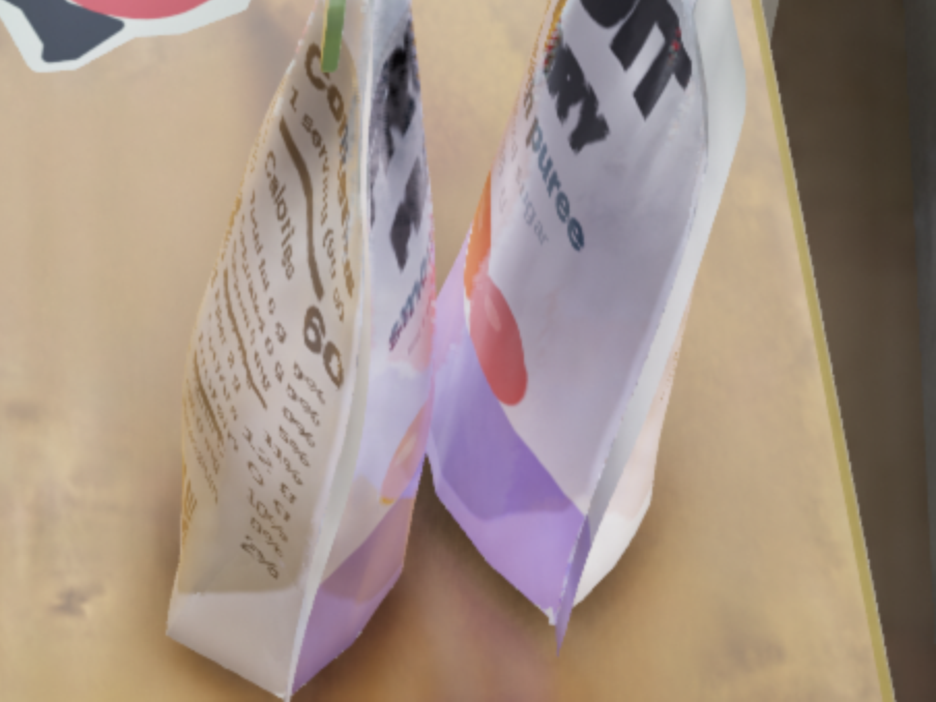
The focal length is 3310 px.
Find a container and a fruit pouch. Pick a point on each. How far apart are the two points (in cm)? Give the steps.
Container: pixel (307, 226), depth ≈ 35.1 cm
Fruit pouch: pixel (642, 102), depth ≈ 35.1 cm
Offset across the image ≈ 3.8 cm
Depth offset = 35.1 - 35.1 = 0.0 cm
Distance = √(offset across the image² + depth offset²) = √(3.8² + 0.0²) = 3.8 cm
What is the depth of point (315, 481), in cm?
36.5
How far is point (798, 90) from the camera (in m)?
1.712
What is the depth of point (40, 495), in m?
0.421
